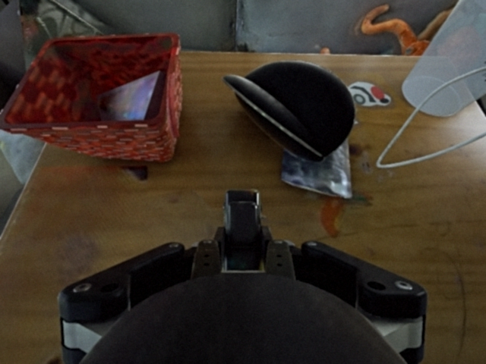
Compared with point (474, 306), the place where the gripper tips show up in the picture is higher.
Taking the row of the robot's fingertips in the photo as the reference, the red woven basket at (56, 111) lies above it.
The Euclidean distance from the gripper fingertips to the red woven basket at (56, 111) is 23cm.
